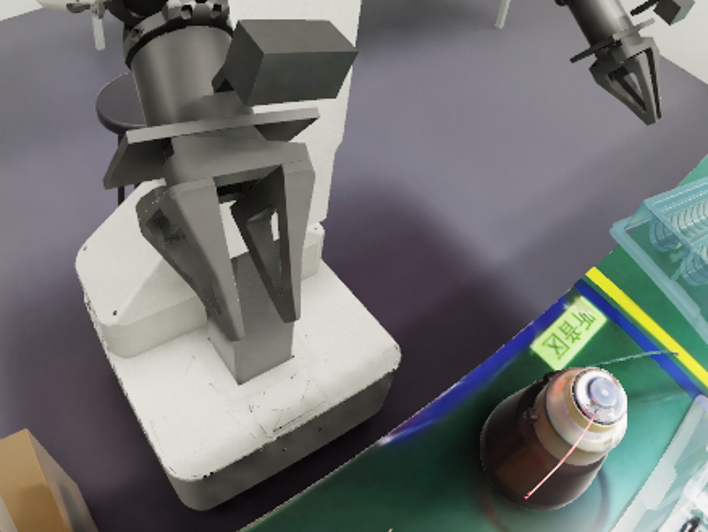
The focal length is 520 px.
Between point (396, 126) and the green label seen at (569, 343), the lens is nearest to the green label seen at (569, 343).
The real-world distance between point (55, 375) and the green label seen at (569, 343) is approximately 1145 millimetres.
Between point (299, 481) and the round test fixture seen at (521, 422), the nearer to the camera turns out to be the round test fixture seen at (521, 422).
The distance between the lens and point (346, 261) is 1503 millimetres.
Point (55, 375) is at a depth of 1109 millimetres.
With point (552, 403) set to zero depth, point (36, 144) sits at 1375 millimetres.
